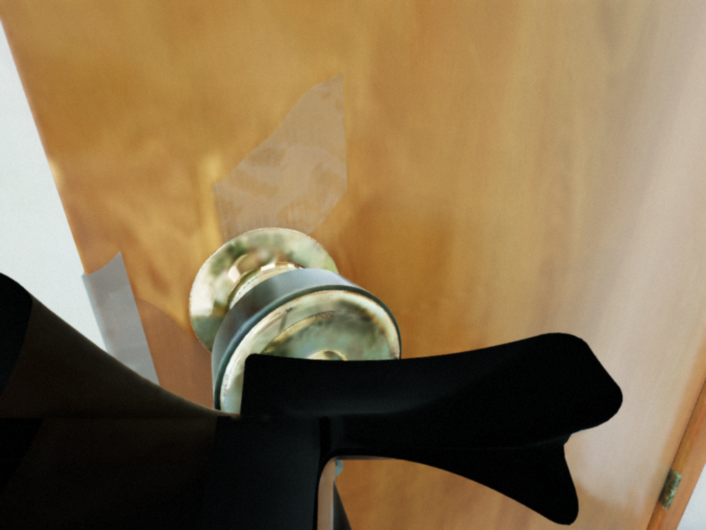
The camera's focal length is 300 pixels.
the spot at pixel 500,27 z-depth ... 6.1 inches
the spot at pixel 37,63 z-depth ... 3.4 inches
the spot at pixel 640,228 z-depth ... 11.5 inches
